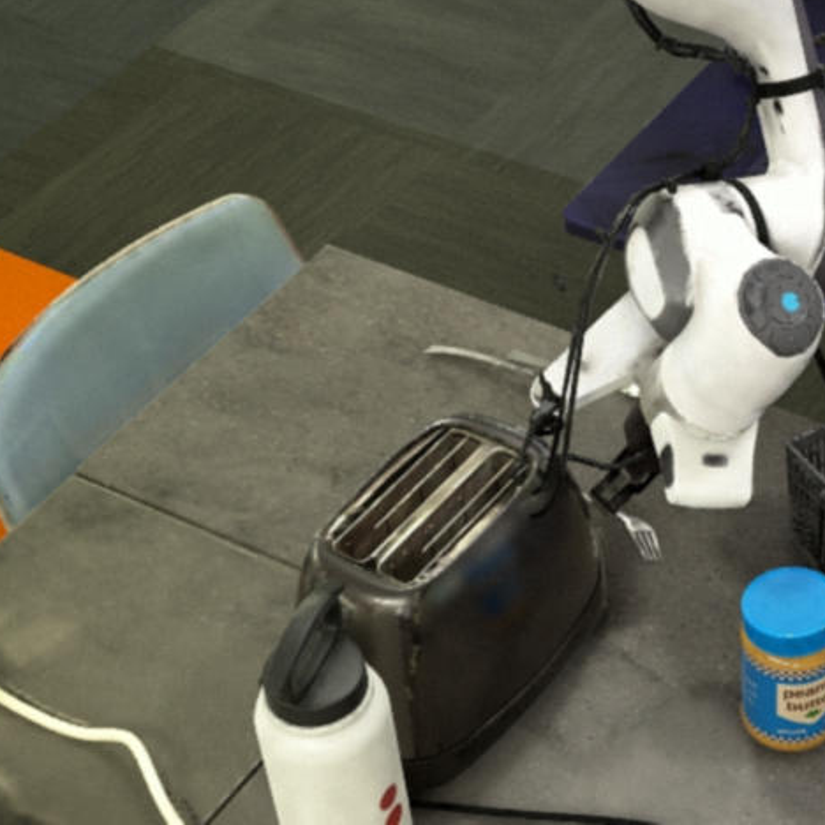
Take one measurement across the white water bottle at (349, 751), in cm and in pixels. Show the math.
Actual size ≈ 8.8 cm
Edges: (266, 768), (396, 742)
Size in the image = sqrt((396 - 266)^2 + (768 - 742)^2) = 133 px
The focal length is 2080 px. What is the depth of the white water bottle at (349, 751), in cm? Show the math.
Depth = focal length * actual size / size in the image = 2080 * 8.8 / 133 = 137.6 cm
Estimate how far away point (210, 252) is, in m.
2.270
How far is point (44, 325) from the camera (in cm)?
213.3
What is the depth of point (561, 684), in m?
1.642
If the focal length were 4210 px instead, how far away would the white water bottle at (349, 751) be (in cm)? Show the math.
Depth = focal length * actual size / size in the image = 4210 * 8.8 / 133 = 278.6 cm
